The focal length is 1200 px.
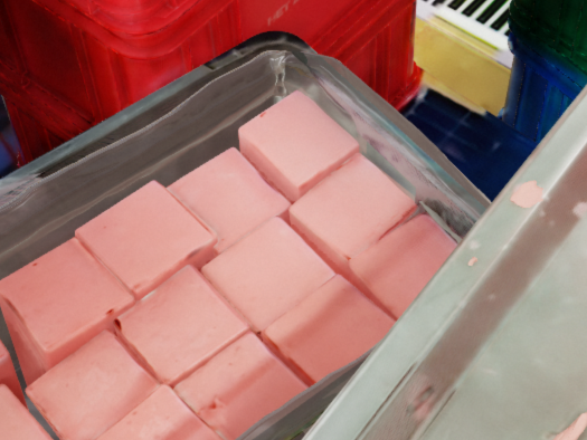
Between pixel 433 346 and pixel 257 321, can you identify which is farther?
pixel 257 321

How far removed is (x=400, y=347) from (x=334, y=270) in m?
0.381

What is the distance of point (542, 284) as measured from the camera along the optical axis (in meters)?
0.773

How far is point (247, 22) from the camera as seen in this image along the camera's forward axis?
129.9 centimetres

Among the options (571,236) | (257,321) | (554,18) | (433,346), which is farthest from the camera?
(554,18)

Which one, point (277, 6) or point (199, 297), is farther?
point (277, 6)

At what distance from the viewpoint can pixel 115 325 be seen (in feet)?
3.421

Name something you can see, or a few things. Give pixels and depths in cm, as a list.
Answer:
- pink block (151, 222): 108.6 cm

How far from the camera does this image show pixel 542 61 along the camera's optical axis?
1701mm

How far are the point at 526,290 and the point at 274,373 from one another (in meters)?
0.293

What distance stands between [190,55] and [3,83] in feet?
1.118

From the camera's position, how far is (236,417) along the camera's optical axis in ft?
3.206

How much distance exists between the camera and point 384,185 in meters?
1.108

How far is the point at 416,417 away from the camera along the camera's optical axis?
2.348 ft

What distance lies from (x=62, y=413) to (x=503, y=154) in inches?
34.22

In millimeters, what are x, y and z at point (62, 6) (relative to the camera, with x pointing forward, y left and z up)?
(1230, 235, 218)

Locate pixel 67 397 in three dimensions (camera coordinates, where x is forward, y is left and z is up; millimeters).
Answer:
(1009, 187, -147)

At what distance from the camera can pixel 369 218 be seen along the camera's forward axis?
109.0 cm
